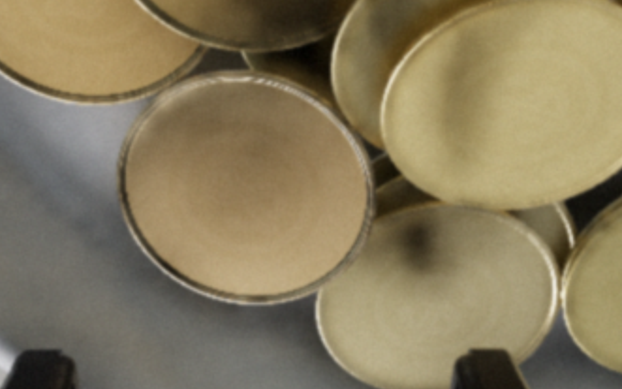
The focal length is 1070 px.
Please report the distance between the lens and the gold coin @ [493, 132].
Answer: approx. 0.130 m
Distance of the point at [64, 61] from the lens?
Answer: approx. 0.128 m
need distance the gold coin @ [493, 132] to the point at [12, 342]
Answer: approx. 0.066 m
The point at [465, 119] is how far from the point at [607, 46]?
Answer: approx. 0.018 m
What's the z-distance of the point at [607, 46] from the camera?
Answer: approx. 0.121 m
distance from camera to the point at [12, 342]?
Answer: approx. 0.135 m
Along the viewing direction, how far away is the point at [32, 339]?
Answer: approx. 0.137 m
